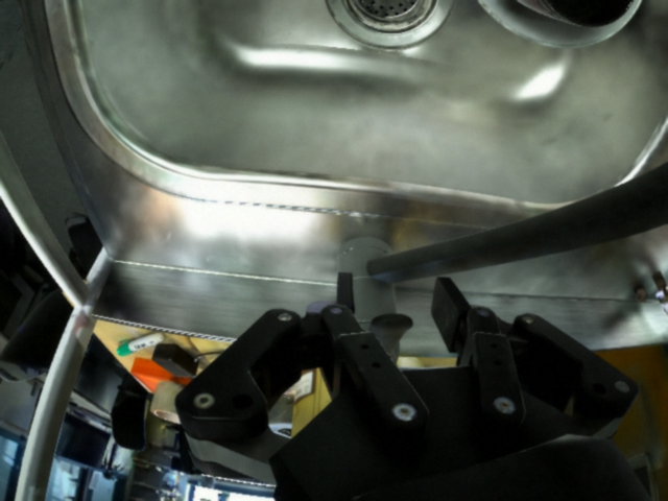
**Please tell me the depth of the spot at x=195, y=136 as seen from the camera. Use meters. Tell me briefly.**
Approximately 0.240 metres.

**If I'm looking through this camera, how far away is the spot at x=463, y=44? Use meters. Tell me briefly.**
Roughly 0.274 metres.

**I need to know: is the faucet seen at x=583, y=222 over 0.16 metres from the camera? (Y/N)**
N

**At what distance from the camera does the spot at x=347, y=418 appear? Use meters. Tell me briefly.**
Maybe 0.077 metres.

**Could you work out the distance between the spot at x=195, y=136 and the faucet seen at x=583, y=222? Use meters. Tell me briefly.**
About 0.251 metres apart.

